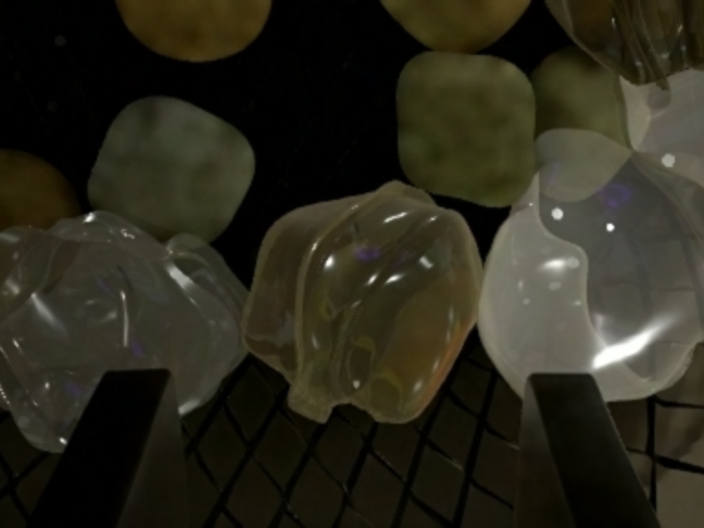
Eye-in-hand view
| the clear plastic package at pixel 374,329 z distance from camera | 11.9 cm |
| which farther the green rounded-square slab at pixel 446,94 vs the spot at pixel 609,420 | the green rounded-square slab at pixel 446,94 |
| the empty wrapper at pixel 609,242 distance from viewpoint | 12.4 cm |
